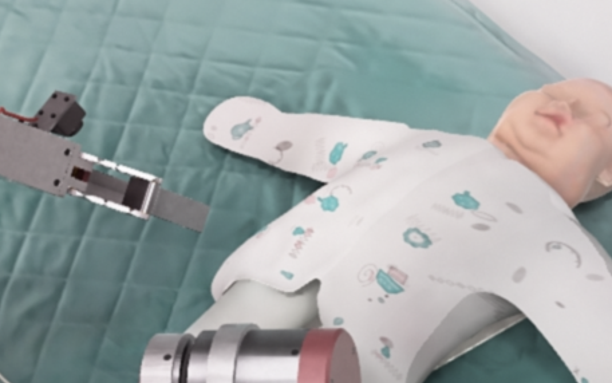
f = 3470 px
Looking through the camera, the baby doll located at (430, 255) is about two hundred sixty-two centimetres away.
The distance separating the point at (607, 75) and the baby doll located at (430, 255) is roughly thirty-seven centimetres.
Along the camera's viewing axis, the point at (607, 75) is two hundred ninety-one centimetres out.
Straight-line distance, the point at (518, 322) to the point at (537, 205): nine centimetres.
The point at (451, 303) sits two hundred sixty-two centimetres from the camera.
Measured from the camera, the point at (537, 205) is two hundred sixty-eight centimetres away.
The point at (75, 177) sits two hundred fifty centimetres from the camera.
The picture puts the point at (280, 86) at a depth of two hundred ninety-two centimetres.
